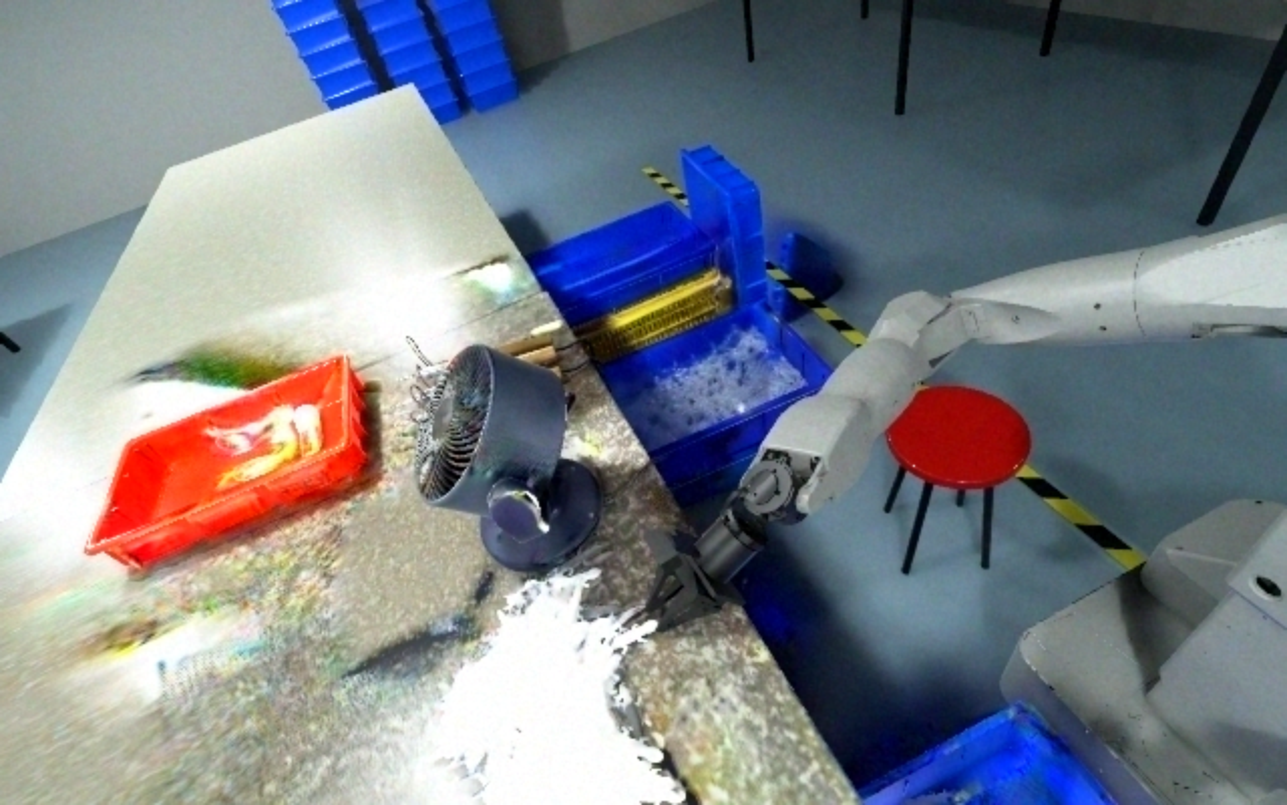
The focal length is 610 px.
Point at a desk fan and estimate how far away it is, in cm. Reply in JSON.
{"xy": [485, 445], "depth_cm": 67.0}
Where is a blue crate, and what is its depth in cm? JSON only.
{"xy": [686, 453], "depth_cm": 159.9}
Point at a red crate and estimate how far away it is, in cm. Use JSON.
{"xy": [179, 471], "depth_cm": 116.4}
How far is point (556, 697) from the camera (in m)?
0.69
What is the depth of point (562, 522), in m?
0.85
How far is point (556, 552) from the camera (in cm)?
82.3
